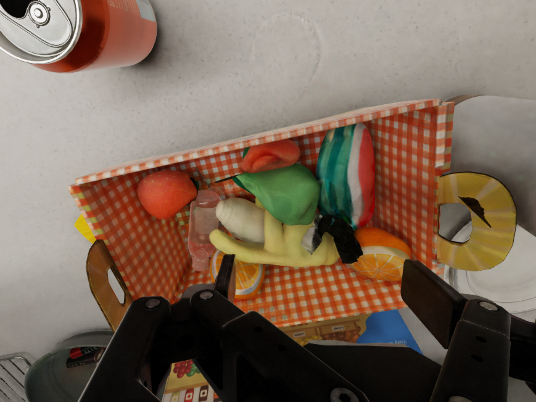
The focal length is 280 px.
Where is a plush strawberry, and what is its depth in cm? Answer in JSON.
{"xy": [181, 190], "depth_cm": 25.4}
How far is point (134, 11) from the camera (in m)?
0.193
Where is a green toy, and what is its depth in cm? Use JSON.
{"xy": [288, 193], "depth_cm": 23.8}
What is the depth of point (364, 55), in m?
0.256
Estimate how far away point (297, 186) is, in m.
0.238
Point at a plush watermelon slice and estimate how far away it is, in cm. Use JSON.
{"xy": [347, 174], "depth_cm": 23.4}
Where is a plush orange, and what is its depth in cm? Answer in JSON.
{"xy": [379, 248], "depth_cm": 24.0}
